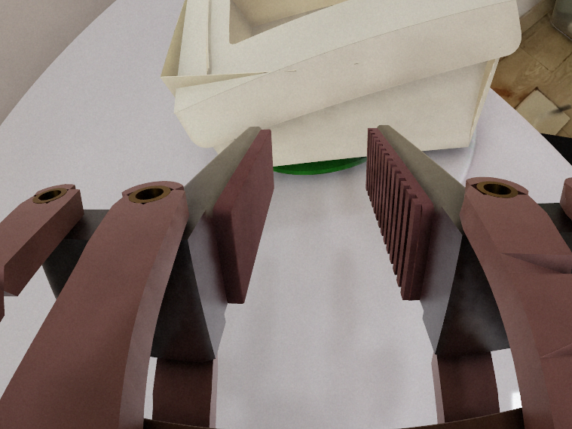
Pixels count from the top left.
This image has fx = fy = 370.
Query: Does the spot at [313, 87] lie closer than 2 in to the tips of the claw?
Result: Yes
Query: What left-right and up-down translation of the end effector aligns it with the spot at [273, 84], leaving depth alone?
Result: Left by 0.6 in / up by 0.8 in
Query: Which direction along each gripper axis, and how far, to get the fingertips on the spot at [231, 82]?
Result: Left by 1.2 in / up by 0.9 in / forward by 0.9 in
Query: Tell me how much farther the gripper must advance to line up with the spot at [273, 84].
Result: 0.7 in
